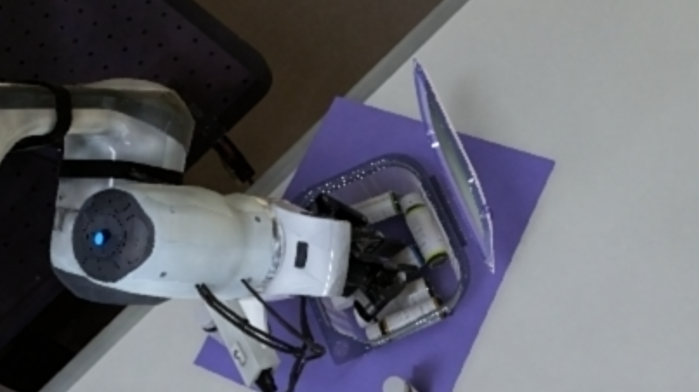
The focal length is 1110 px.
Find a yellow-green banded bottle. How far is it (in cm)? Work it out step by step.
Pixel: (420, 214)
Opposite edges: (406, 194), (440, 265)
Apparent size = √((440 − 406)² + (265 − 194)²) = 79 px
Actual size ≈ 8.1 cm
Depth = focal length × actual size ÷ apparent size = 1110 × 8.1 ÷ 79 = 113.8 cm
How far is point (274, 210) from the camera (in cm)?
91.1
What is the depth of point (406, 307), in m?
1.09
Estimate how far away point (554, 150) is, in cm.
115.7
